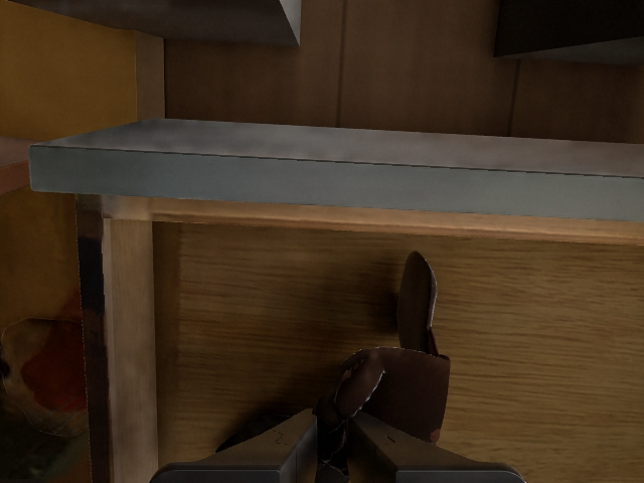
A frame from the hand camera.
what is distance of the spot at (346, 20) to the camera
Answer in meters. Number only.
0.531
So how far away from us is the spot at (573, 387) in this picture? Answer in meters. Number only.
0.299
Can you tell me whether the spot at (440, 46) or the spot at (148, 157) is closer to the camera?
spot at (148, 157)
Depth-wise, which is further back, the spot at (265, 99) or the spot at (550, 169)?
spot at (265, 99)
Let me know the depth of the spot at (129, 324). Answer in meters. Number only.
0.246
